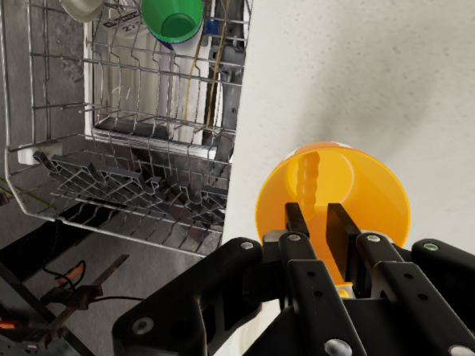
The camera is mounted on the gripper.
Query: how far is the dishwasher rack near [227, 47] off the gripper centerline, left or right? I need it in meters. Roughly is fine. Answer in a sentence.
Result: Seen from the wrist camera, the dishwasher rack near [227, 47] is offset from the fingertips by 0.07 m left.
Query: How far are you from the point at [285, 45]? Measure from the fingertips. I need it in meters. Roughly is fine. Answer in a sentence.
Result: The point at [285, 45] lies roughly 0.12 m from the fingertips.
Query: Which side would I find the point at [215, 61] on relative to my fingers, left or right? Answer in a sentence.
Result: The point at [215, 61] lies to the gripper's left.
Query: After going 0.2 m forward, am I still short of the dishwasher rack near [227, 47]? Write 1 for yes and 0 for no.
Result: 1
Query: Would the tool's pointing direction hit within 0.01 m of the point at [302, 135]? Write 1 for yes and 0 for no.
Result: 0
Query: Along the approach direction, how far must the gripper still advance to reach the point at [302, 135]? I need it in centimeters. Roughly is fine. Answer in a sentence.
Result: Moving straight along its axis, the tool tip reaches the level of the point at [302, 135] after 8 cm.
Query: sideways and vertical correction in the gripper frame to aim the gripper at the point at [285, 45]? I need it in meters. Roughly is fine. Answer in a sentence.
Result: To line the gripper up with the point at [285, 45] in its own frame, it should move 0.01 m left and 0.09 m up.
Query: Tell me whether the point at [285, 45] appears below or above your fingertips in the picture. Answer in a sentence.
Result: In the picture, the point at [285, 45] is above the fingertips.
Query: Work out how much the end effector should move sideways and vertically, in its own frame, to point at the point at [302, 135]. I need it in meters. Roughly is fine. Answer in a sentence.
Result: In the gripper's own frame, pointing the fingers straight at the point at [302, 135] calls for a shift of 0.01 m right and 0.03 m up.
